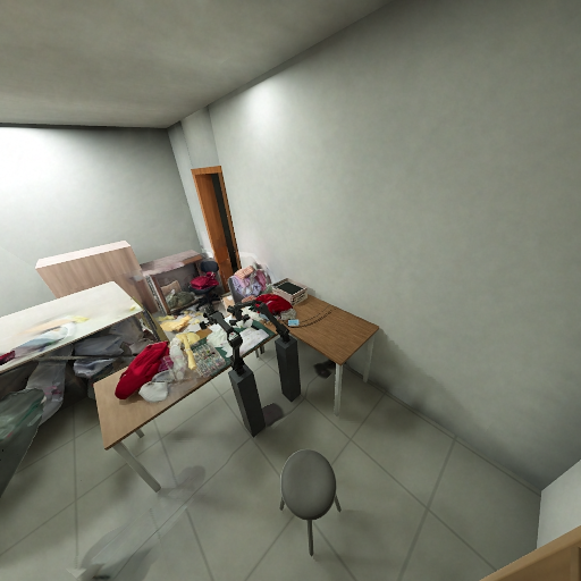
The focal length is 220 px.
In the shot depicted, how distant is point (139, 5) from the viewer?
99.2 centimetres

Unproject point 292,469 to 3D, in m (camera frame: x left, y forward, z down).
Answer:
(-0.010, 1.297, 1.068)

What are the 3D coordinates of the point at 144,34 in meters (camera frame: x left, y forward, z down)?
(0.807, 1.201, -1.415)

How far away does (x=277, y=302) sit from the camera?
2232 mm

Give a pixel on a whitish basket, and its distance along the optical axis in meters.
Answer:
(278,291), 2.427 meters

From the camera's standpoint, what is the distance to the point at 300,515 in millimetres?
1138

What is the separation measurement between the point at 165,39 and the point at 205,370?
209.0cm

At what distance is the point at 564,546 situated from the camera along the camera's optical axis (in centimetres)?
38.6

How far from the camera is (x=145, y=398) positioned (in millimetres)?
1462

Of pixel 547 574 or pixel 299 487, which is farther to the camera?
pixel 299 487

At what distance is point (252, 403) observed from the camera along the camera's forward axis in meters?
1.746

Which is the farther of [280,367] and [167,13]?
[280,367]

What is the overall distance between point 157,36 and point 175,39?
0.095 m

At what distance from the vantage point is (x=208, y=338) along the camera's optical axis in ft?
6.478

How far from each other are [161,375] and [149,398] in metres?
0.167

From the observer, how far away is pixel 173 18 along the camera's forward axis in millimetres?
1097

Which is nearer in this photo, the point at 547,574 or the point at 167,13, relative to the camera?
the point at 547,574

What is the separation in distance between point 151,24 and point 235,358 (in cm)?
192.1
